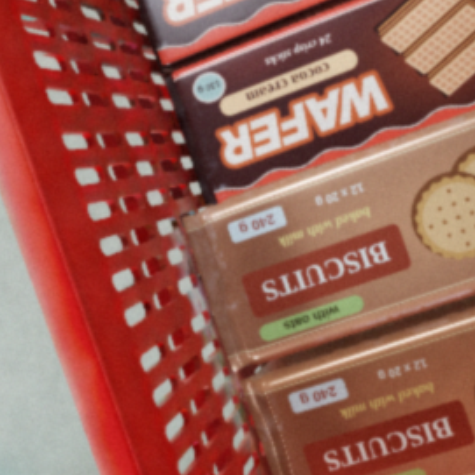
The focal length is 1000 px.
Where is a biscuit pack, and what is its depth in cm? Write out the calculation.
Position in the image: (330, 228)
Opposite edges: (390, 142), (444, 304)
Size in the image = √((444 − 390)² + (304 − 142)²) = 171 px
Real size ≈ 8.4 cm
Distance = focal length × real size / size in the image = 1000 × 8.4 / 171 = 49.1 cm
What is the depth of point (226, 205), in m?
0.507
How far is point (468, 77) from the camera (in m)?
0.545
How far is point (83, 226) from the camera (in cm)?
40.3
